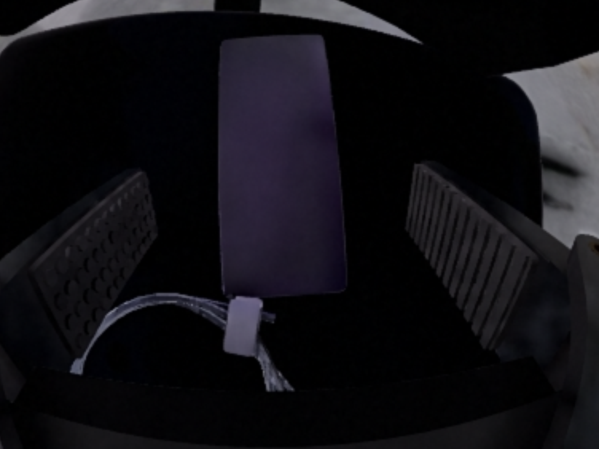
<question>Give me the range from the camera to the white coiled cable seen at (x=239, y=320). Reply in plain English.</question>
<answer>14.4cm or so.</answer>
<question>Distance from the dark purple flat box seen at (x=279, y=150) to the white coiled cable seen at (x=239, y=320)? Reply in plain English.</question>
<answer>The distance is about 8.7cm.</answer>
<question>What's the z-distance of pixel (x=458, y=190) from the camera? Reply in plain English.</question>
<answer>Looks like 6.9cm.</answer>
<question>If I'm looking through this camera, how far away is the dark purple flat box seen at (x=279, y=150)? Reply in plain English.</question>
<answer>15.8cm.</answer>
<question>Between pixel (x=67, y=249) and pixel (x=311, y=368), what's closest to the camera? Reply in plain English.</question>
<answer>Pixel (x=67, y=249) is nearer the lens.</answer>
<question>Work out how far pixel (x=360, y=355) is from the camera's viewpoint. Reply in plain English.</question>
<answer>Its depth is about 16.1cm.</answer>
